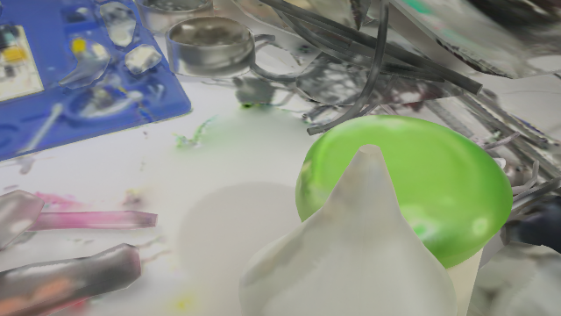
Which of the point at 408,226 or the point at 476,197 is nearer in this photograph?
the point at 408,226

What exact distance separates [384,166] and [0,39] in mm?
472

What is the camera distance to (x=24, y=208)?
254 mm

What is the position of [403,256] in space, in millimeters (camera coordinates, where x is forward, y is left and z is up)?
(110, -29, -23)

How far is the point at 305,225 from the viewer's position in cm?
11.8

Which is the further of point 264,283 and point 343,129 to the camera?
point 343,129

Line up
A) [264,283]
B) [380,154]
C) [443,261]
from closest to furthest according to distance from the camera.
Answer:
1. [380,154]
2. [264,283]
3. [443,261]

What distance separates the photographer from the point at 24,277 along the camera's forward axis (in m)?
0.232

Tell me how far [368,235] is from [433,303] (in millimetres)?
28

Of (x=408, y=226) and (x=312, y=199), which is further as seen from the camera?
(x=312, y=199)

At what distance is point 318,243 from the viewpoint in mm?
112

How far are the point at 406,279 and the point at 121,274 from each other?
177 millimetres

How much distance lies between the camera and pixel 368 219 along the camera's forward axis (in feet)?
0.342

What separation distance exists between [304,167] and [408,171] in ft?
0.135

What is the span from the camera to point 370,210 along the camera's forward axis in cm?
10.3

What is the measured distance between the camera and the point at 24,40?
18.98 inches

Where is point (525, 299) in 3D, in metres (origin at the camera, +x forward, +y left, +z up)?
(0.218, -0.114, -0.066)

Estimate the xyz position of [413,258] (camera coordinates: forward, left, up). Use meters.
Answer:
(0.112, -0.032, -0.024)

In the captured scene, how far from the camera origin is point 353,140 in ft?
0.650

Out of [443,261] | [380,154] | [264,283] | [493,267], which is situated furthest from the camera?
[493,267]

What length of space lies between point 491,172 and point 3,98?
38.9 cm

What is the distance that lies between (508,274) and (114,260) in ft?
0.659

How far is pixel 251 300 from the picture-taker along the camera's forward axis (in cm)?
12.6
